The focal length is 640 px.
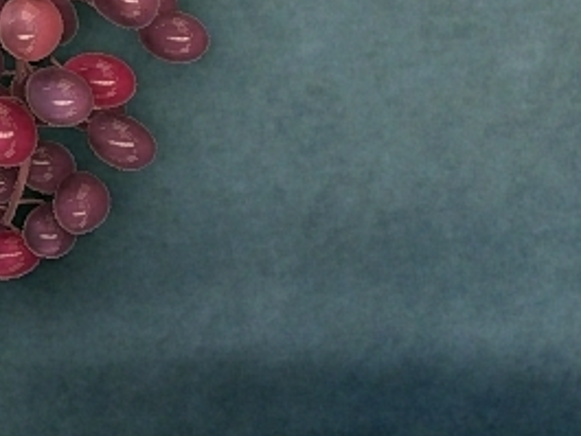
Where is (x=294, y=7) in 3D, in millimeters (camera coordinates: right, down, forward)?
(3, -78, 234)

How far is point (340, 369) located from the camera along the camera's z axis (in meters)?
0.258

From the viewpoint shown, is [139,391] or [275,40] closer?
[275,40]

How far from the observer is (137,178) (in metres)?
0.253

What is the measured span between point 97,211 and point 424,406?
14.4 cm

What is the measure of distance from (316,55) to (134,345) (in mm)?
132

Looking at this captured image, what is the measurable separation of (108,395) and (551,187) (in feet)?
0.626

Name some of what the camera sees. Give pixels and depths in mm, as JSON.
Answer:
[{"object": "red grapes", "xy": [31, 18], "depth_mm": 204}]

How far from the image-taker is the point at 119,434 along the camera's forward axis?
274 millimetres

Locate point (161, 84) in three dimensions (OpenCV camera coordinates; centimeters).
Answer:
(-4.5, -5.0, 24.5)

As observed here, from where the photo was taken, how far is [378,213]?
24.5cm

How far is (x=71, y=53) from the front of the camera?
0.811ft

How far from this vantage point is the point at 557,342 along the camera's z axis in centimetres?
24.6

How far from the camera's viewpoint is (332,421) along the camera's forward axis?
0.263 metres

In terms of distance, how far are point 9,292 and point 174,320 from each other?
63 millimetres

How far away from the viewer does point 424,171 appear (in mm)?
239
